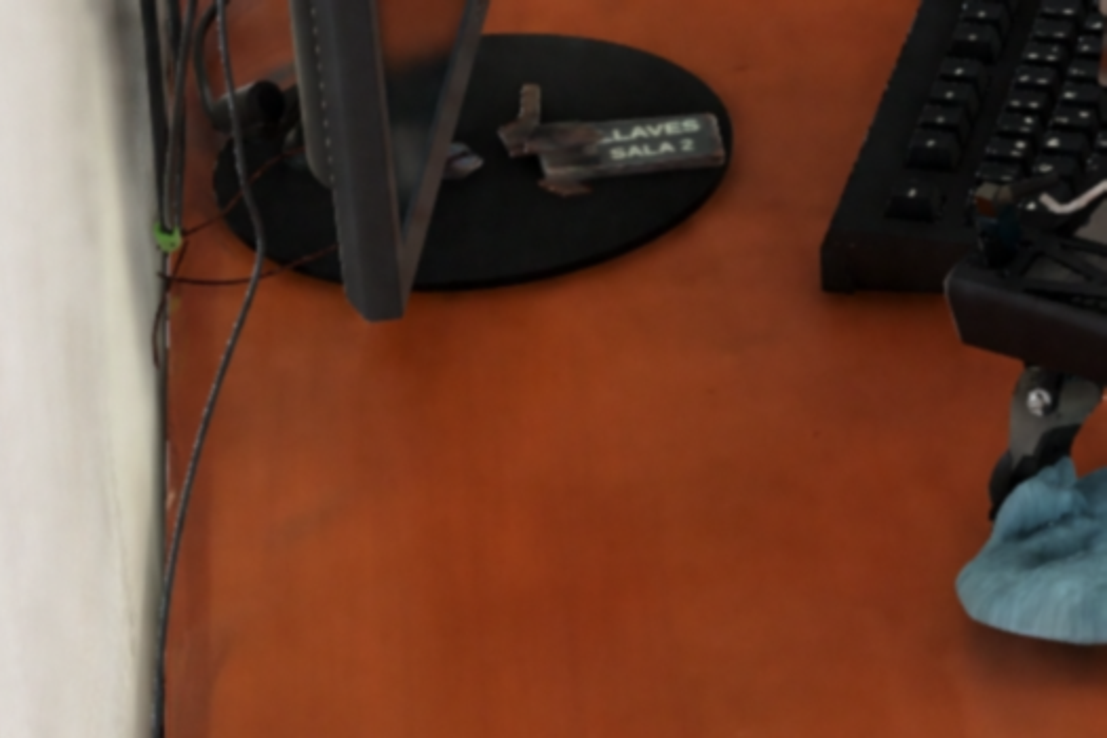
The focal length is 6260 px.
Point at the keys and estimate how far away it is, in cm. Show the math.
Location: (566, 171)
Endpoints: (498, 132), (700, 166)
Size in the image = sqrt((700 - 498)^2 + (166 - 132)^2) = 205 px
Actual size ≈ 7.9 cm
Distance = focal length * actual size / size in the image = 6260 * 7.9 / 205 = 241.2 cm
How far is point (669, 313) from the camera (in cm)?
231.3
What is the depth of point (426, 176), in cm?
225.7
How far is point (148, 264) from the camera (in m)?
2.347
